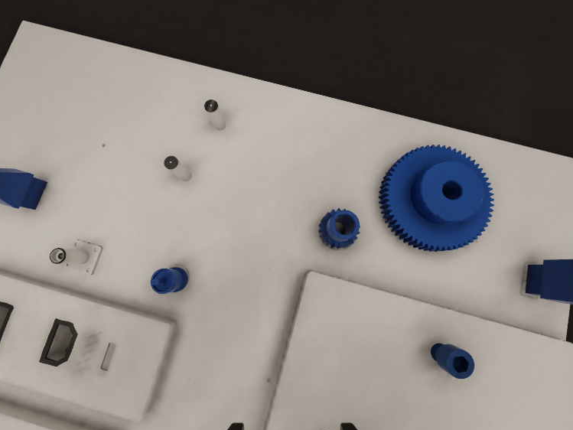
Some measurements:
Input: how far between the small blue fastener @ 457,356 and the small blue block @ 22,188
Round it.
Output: 25 cm.
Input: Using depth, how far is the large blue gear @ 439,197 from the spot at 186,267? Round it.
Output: 15 cm.
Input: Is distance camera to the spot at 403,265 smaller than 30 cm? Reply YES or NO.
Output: YES.
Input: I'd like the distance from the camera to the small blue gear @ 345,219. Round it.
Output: 13 cm.
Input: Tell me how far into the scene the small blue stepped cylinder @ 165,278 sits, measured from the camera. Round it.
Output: 12 cm.
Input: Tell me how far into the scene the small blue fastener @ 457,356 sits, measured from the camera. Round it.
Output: 10 cm.
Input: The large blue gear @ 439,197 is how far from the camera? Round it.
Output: 13 cm.
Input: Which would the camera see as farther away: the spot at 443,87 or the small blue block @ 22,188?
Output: The spot at 443,87.
